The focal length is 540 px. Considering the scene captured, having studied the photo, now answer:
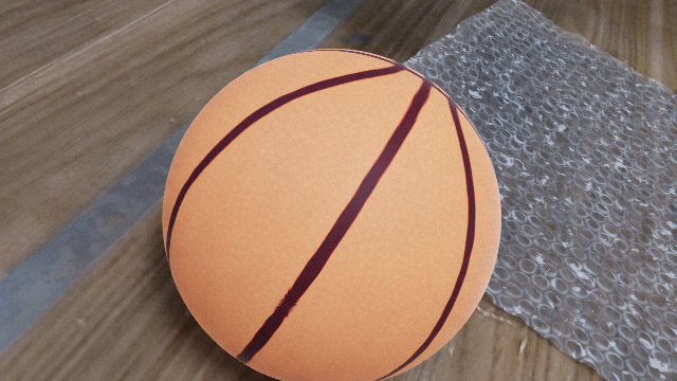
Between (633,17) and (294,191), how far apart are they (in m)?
0.539

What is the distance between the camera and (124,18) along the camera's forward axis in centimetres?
35.0

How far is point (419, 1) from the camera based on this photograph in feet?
1.513

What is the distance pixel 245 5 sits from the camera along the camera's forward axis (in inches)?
15.51

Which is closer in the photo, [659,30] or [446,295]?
[446,295]

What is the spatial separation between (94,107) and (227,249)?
187 millimetres

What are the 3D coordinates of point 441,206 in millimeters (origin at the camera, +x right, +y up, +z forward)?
(28, -4, 144)

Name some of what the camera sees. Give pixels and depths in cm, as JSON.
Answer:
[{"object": "orange ball", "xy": [355, 236], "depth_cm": 13.6}]

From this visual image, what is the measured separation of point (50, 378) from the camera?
191mm

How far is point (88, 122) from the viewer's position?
0.918 feet

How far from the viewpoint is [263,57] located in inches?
13.93

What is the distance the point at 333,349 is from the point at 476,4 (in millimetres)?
415

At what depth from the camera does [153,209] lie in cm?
25.1

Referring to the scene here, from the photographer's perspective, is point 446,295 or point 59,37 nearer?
point 446,295

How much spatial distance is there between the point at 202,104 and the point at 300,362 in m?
0.197

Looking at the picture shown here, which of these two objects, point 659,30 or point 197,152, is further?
point 659,30

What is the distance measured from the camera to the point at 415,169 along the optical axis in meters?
0.142

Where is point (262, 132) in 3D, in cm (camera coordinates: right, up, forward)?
(-2.0, 1.5, 14.4)
